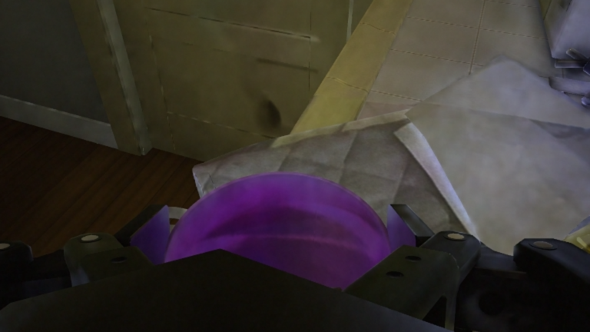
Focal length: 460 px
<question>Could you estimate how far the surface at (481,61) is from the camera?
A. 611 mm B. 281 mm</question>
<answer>A.</answer>
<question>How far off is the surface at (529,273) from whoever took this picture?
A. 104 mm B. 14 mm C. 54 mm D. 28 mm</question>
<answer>A.</answer>
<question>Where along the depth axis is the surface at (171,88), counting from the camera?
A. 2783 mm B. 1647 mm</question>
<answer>B.</answer>
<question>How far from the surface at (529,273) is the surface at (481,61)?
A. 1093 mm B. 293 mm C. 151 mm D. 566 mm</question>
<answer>D.</answer>
